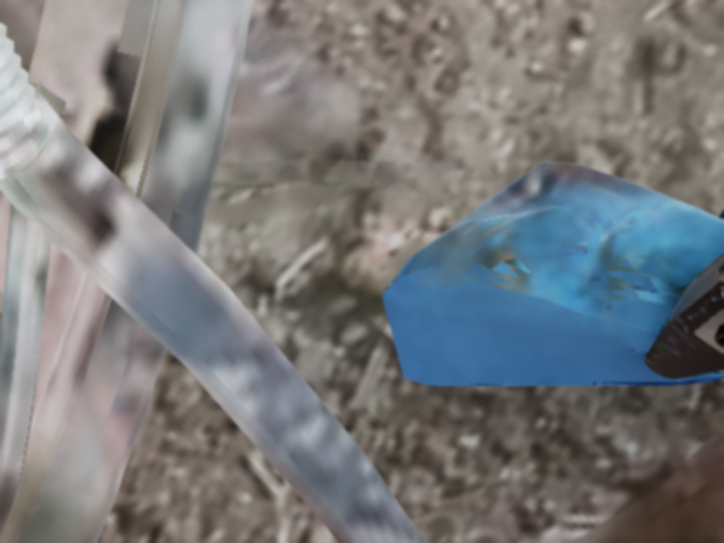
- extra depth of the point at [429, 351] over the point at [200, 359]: 7.1 in.
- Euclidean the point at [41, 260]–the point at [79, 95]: 7.1 in.
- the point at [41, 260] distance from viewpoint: 17.6 in.
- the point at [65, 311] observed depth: 24.1 in.
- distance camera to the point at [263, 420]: 19.3 in.
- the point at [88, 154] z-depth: 17.8 in.
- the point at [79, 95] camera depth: 24.6 in.
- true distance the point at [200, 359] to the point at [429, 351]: 7.3 in.
